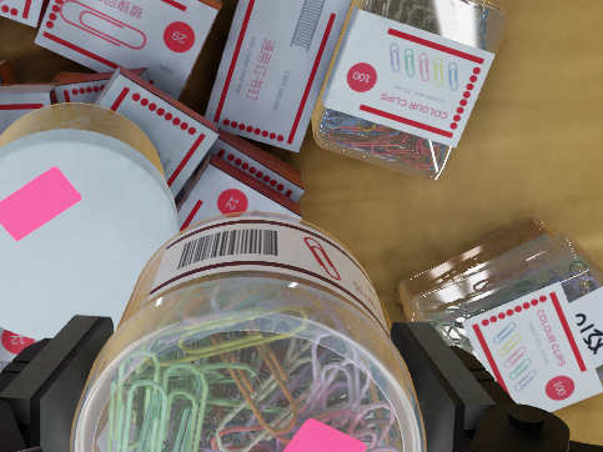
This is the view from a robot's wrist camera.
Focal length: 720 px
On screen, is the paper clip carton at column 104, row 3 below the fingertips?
no
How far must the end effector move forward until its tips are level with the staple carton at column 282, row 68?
12.4 centimeters
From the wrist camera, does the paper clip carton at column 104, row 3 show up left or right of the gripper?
left
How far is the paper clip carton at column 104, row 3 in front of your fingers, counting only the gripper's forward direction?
10.6 centimeters
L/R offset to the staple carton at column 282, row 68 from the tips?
1.1 centimeters to the right
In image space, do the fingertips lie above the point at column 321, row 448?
yes
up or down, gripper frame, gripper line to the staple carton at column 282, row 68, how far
5.6 centimeters up
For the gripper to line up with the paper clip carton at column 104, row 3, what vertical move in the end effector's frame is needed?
7.8 centimeters up
